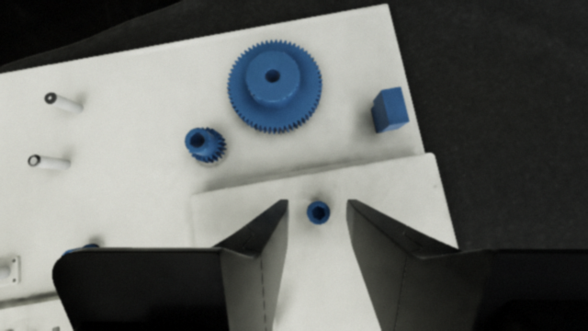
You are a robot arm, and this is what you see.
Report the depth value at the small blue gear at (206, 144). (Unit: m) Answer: Roughly 0.135 m from the viewpoint.
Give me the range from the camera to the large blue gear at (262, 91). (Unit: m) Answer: The large blue gear at (262, 91) sits about 0.138 m away.
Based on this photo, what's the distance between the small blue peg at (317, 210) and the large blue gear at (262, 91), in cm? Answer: My estimate is 7.7 cm.
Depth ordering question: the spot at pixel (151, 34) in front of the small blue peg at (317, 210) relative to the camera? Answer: no
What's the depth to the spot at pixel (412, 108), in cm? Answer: 15.4 cm or so.
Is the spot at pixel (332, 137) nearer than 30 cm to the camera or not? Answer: yes
